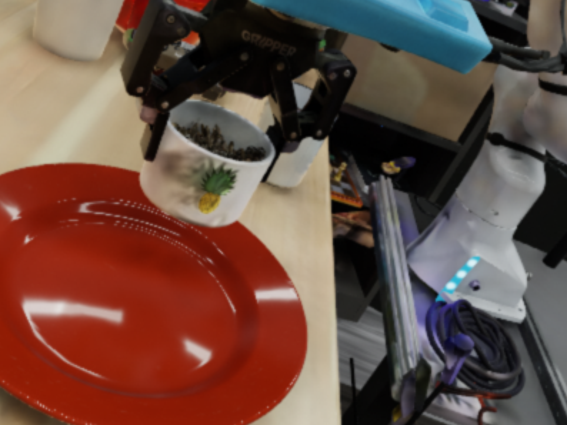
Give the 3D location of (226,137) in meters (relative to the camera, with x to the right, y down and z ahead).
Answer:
(-0.042, -0.055, 0.466)

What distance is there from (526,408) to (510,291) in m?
0.20

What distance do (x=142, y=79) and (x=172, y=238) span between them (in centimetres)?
18.1

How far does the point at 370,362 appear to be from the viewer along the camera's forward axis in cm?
214.8

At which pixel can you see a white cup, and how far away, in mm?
(77, 12), 670 mm

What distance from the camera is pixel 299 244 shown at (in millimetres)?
604

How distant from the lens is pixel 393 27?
30.5cm

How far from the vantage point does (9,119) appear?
56.2cm

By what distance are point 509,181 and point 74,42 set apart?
0.65m

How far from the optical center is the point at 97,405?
0.35 m

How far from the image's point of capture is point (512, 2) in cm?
173.2

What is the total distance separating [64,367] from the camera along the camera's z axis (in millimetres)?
379

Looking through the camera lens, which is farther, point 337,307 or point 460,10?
point 337,307

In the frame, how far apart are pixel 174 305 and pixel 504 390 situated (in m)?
0.66

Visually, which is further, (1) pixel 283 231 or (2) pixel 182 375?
(1) pixel 283 231

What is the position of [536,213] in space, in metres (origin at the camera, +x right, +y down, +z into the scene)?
(0.763, 0.001, 1.955)

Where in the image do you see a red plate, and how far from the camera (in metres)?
[57, 254], 0.450 metres

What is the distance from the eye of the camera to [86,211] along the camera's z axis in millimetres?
495
